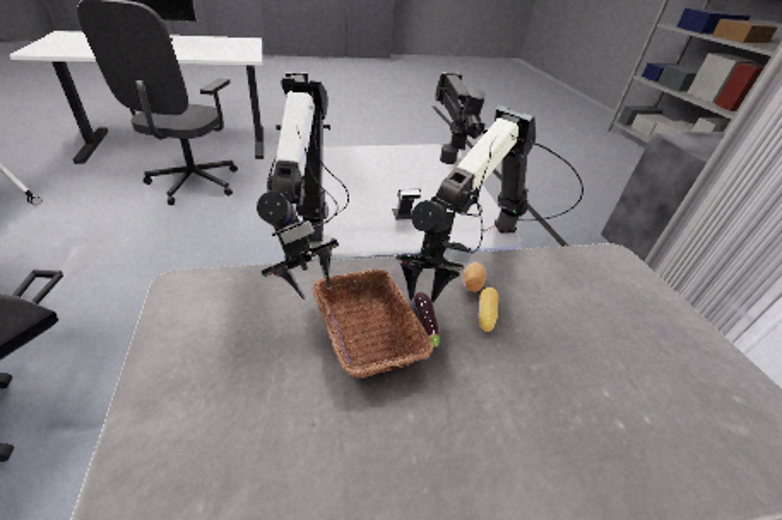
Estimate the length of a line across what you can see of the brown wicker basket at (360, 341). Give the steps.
True size: about 19.5 cm
Edge pixels: (328, 335), (408, 305)
Size in the image = sqrt((408 - 328)^2 + (335 - 305)^2) = 85 px
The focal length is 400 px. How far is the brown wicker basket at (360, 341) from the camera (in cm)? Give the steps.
Distance = focal length * true size / size in the image = 400 * 19.5 / 85 = 91.8 cm
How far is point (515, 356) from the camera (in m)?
0.899
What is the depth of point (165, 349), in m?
0.847
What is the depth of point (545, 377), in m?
0.861
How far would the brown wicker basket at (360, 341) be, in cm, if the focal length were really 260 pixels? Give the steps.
Distance = focal length * true size / size in the image = 260 * 19.5 / 85 = 59.6 cm
